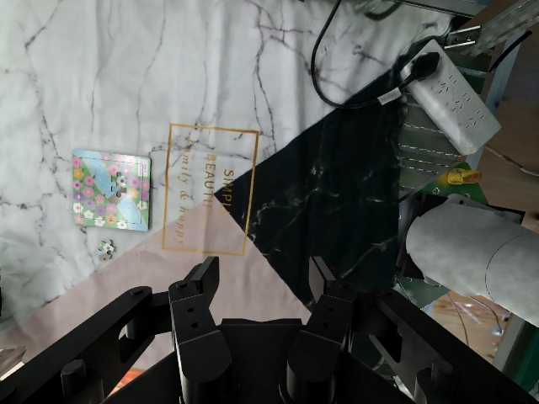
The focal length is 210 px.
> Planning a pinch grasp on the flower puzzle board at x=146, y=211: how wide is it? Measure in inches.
5.9 in
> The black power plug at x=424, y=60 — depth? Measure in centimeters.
36.4 cm
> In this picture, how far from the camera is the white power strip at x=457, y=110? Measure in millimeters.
390 mm
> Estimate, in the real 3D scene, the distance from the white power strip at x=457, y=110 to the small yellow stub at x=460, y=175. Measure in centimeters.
11.8 cm
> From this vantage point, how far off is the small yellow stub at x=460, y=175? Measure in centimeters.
39.8 cm
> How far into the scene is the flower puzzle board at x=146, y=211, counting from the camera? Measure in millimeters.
431 mm
